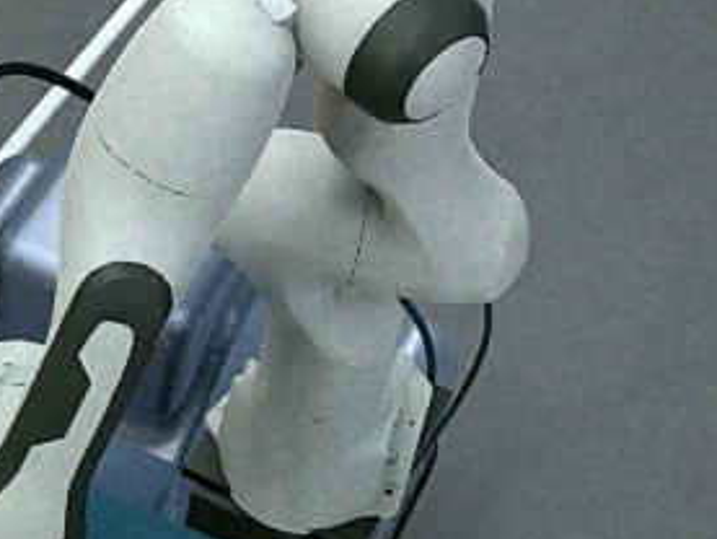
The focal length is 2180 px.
Need depth of the spot at pixel (324, 182) from the camera. Answer in metres. No need to be exact. Just the number. -> 1.6
The spot at pixel (213, 255) vs the spot at pixel (192, 45): how much deeper into the scene is the first in metres? No need to be exact. Just the number. -> 0.7
How far is the spot at pixel (301, 19) to the spot at pixel (324, 182) in metres? No need to be exact. Just the number. -> 0.3
